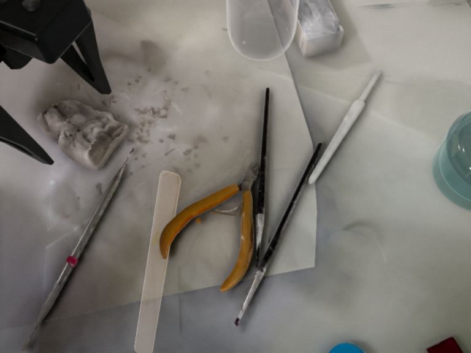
Query: Which one is more distant from the lens: the long black brush located at (254, 283) or the white stick located at (357, 104)?
Result: The white stick
Query: How wide is the lumpy chunk located at (71, 125) where the fingers would close on it? (in meters) Roughly is fine.
Result: 0.04 metres
Query: The length of the lumpy chunk located at (71, 125) is what? (in meters) Roughly is fine.
Result: 0.06 metres
